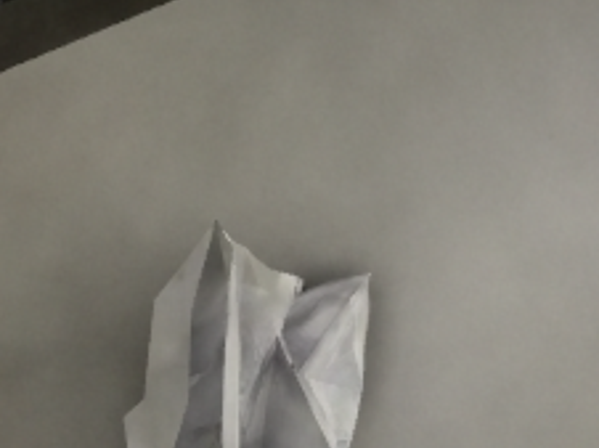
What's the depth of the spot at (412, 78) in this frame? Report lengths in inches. The spot at (412, 78) sits about 8.6 in away.
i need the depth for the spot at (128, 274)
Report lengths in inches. Somewhere near 8.5 in.
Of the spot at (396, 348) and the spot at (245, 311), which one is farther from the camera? That would be the spot at (396, 348).
